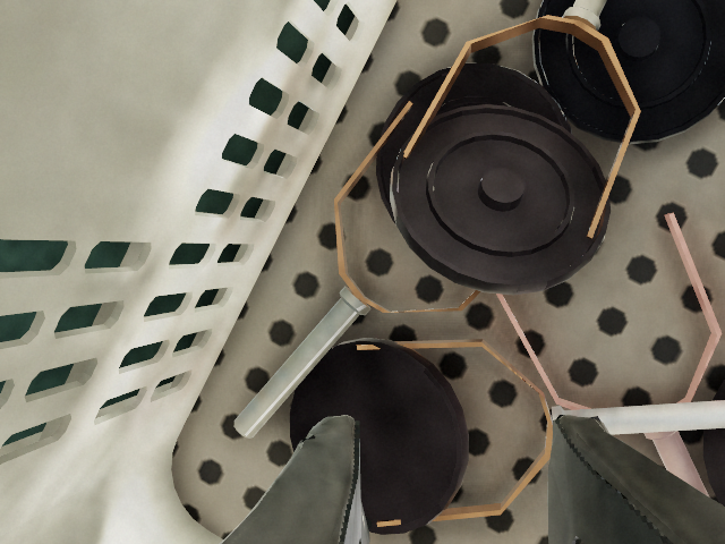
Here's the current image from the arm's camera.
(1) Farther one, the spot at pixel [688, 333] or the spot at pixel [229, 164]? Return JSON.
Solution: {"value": "spot at pixel [688, 333]"}
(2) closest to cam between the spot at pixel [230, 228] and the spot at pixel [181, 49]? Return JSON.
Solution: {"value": "spot at pixel [181, 49]"}
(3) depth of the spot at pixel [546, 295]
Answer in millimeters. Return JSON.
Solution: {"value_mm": 280}
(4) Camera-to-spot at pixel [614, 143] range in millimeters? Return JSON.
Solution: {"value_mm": 274}
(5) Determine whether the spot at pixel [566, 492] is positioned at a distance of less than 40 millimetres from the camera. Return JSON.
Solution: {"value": false}
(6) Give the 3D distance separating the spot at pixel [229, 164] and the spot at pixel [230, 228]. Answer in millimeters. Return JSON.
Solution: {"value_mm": 30}
